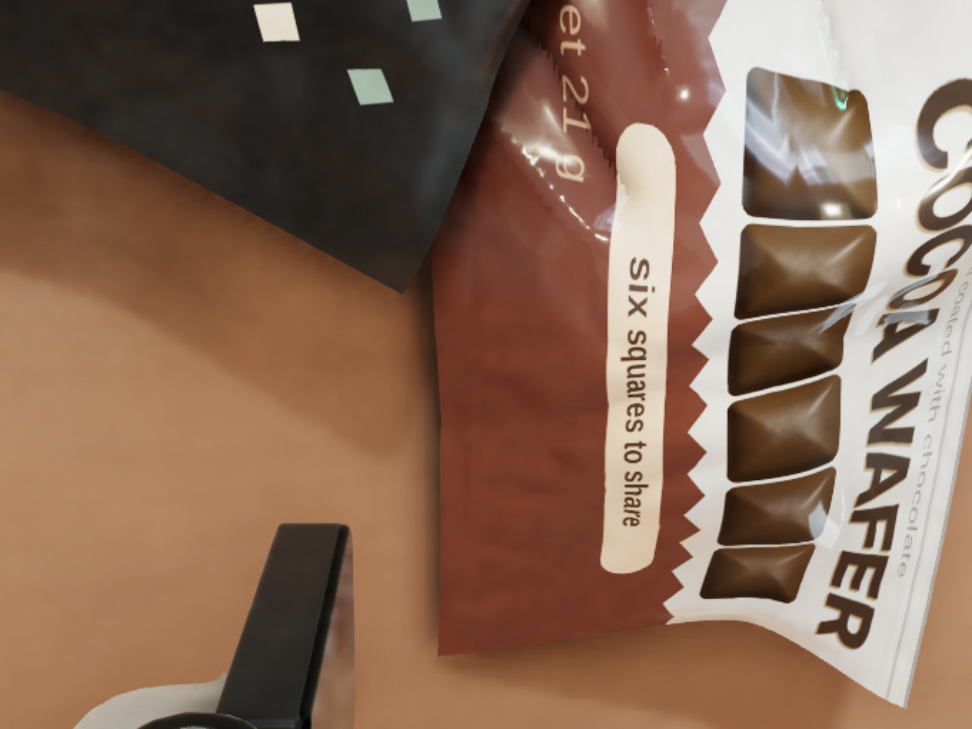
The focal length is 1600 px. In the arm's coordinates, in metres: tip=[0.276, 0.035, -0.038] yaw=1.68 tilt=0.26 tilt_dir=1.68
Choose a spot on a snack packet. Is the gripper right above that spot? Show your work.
Snack packet: at (662, 348)
Going straight down, the gripper lands at: (671, 450)
Offset right in the picture ~ -0.003 m
Offset up in the picture ~ 0.013 m
Picture right, in the arm's axes = (cos(yaw), sin(yaw)) = (cos(1.68), sin(1.68)) = (-0.109, 0.994)
Picture up, in the arm's axes = (-sin(yaw), cos(yaw)) = (-0.994, -0.109)
Move = offset right * picture right + offset up * picture up = -0.003 * (-0.109, 0.994) + 0.013 * (-0.994, -0.109) = (-0.013, -0.004) m
Goal = tip + move = (0.276, 0.035) + (-0.013, -0.004) = (0.263, 0.031) m
Distance to move = sqrt((-0.013)**2 + (-0.004)**2) = 0.014 m
Lined up (within 0.02 m)? 0.014 < 0.02, so yes
